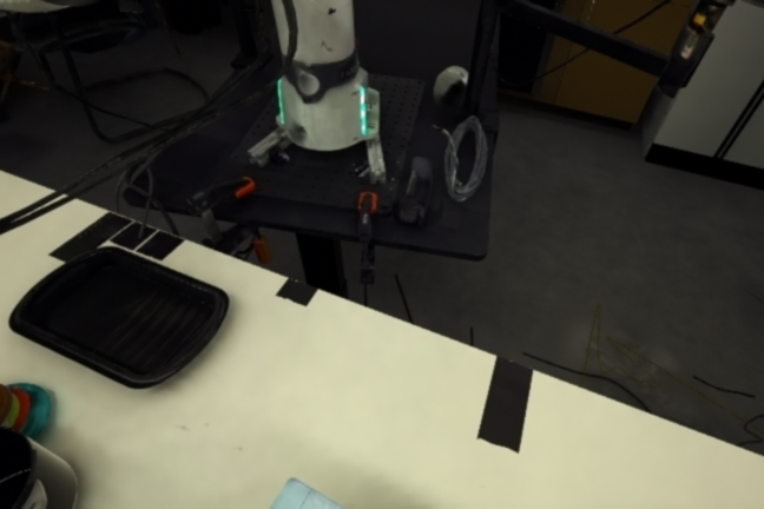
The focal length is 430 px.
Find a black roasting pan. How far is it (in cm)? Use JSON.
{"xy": [144, 341], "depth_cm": 55.2}
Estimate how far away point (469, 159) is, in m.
0.832
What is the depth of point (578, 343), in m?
1.507
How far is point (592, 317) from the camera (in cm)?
158.5
